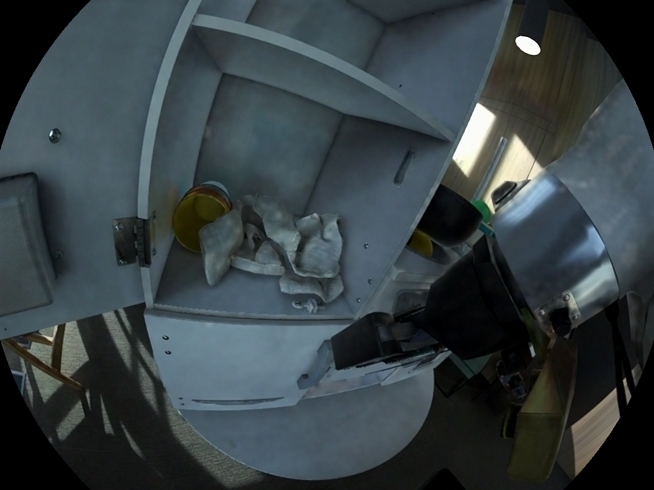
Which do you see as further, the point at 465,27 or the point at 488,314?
the point at 465,27

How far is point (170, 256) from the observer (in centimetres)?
24.4

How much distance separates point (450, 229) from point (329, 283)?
200mm

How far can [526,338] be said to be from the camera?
0.092 meters

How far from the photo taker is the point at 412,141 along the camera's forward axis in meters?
0.242

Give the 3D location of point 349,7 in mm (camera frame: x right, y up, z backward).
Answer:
(41, 434, -270)

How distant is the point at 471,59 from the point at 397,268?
0.258 metres

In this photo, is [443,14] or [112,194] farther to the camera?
[443,14]

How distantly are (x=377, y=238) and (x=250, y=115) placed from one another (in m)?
0.299

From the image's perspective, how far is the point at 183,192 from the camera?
291mm

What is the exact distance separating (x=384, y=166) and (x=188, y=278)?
273 mm

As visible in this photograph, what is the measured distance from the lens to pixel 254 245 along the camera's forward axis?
302 mm

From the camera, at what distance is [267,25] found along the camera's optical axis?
0.259 metres

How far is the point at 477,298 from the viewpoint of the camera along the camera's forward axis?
0.340ft

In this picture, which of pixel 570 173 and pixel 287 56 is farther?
pixel 287 56

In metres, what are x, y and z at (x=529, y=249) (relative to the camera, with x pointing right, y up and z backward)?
(0.091, -0.002, -0.077)

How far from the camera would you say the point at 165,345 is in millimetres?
202

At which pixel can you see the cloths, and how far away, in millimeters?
[253,252], 309 millimeters
